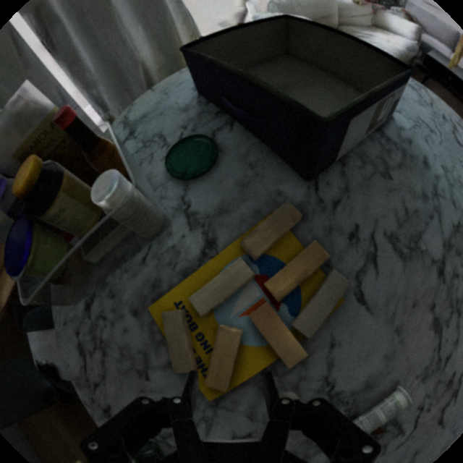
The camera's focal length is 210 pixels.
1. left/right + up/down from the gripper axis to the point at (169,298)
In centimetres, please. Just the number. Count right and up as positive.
[-7.4, 4.9]
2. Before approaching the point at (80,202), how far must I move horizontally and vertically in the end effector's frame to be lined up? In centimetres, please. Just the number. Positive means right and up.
[-19.4, 16.6]
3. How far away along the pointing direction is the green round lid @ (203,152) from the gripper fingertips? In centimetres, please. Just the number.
13.8
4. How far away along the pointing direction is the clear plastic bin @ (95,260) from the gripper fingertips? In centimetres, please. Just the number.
6.6
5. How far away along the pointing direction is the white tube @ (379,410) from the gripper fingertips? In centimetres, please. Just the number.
0.7
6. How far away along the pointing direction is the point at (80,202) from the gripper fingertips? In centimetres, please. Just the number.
6.4
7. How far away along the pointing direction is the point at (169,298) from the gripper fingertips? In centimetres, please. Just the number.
9.3
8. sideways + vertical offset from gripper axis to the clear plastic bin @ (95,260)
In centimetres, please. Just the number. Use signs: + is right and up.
[-16.5, 9.3]
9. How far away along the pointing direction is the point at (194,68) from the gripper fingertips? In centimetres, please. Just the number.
10.1
